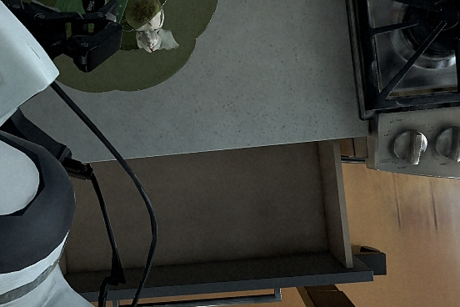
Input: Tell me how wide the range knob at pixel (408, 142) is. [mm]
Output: 55 millimetres
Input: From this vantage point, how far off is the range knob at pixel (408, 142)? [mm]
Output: 652 millimetres
